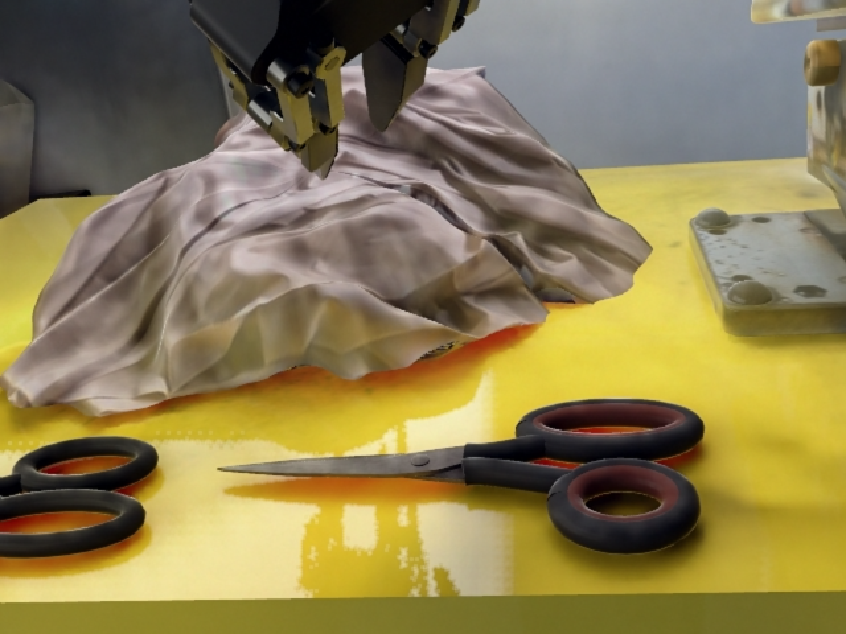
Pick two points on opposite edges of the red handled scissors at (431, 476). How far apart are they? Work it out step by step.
Real size ≈ 14.9 cm
Edge pixels: (282, 476), (683, 476)
Size in the image = 683 − 282 = 401 px
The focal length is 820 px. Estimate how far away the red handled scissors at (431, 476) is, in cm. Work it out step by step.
Depth = focal length × real size / size in the image = 820 × 14.9 / 401 = 30.5 cm
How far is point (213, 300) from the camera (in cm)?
39.7
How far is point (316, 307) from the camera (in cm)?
37.6
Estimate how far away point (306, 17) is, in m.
0.21
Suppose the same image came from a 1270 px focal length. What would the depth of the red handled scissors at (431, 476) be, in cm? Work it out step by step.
Depth = focal length × real size / size in the image = 1270 × 14.9 / 401 = 47.2 cm
